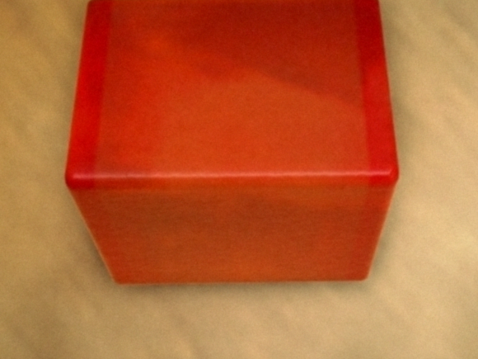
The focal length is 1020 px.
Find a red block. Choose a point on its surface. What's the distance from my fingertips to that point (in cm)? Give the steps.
Where the fingertips would meet: at (263, 355), depth ≈ 10.6 cm
Red block: at (264, 141), depth ≈ 11.7 cm
Ahead = object depth - fingertip depth = 11.7 - 10.6 = 1.1 cm
Right of the fingertips ≈ 0.0 cm
Down from the fingertips ≈ -2.3 cm
Distance = sqrt(ahead^2 + right^2 + down^2) = sqrt(1.1^2 + 0.0^2 + (-2.3)^2) = 2.5 cm
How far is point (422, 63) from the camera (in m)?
0.155
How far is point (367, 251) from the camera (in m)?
0.138
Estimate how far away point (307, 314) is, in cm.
15.3
